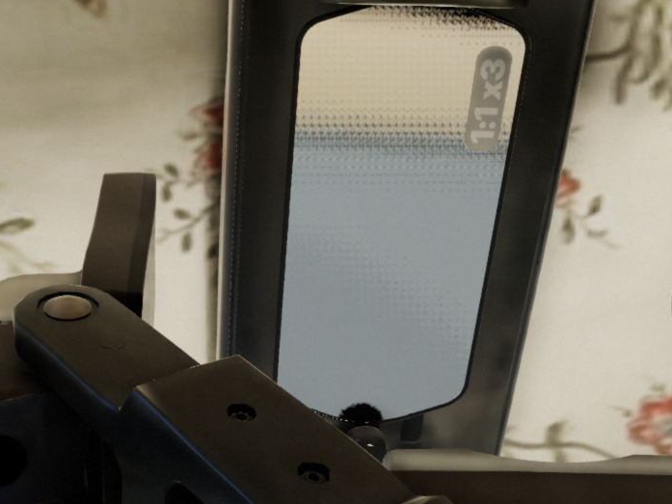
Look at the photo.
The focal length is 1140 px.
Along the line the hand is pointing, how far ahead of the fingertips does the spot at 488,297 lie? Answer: Close to 0.029 meters.
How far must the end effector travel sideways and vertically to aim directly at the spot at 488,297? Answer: 0.022 meters right and 0.029 meters down, roughly.
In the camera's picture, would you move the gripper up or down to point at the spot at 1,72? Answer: Up.
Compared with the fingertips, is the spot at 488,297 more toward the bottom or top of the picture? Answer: The spot at 488,297 is nearer the bottom of the picture than the fingertips.
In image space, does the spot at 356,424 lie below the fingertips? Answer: Yes.
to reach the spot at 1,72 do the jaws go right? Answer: No
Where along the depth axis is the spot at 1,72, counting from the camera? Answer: Estimated at 0.195 meters.
